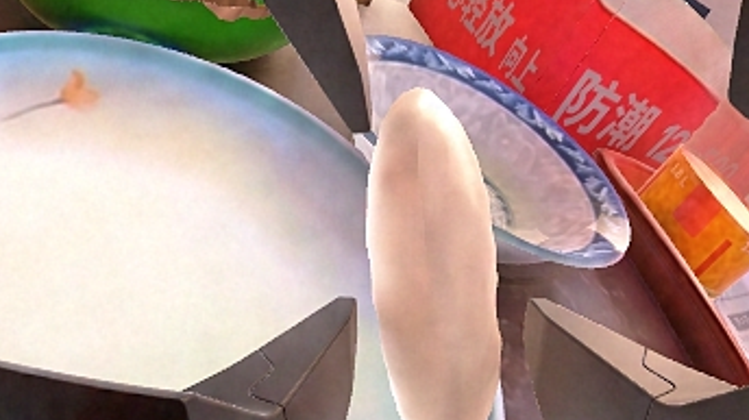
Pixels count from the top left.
Input: Is pixel (144, 242) positioned less than 23 cm from the arm's fingertips? Answer in JSON.
Output: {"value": true}
Input: Determine whether pixel (521, 46) is positioned to the right of the gripper in the frame. Answer in JSON.
Output: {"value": true}
Input: If the end effector travels 70 cm straight along where it's pointed, does it stop short of pixel (521, 46)? Answer in JSON.
Output: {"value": false}
Input: Operator here: in the gripper camera, should I jog up or down to aim at pixel (521, 46)? Answer in JSON.
Output: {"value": "up"}
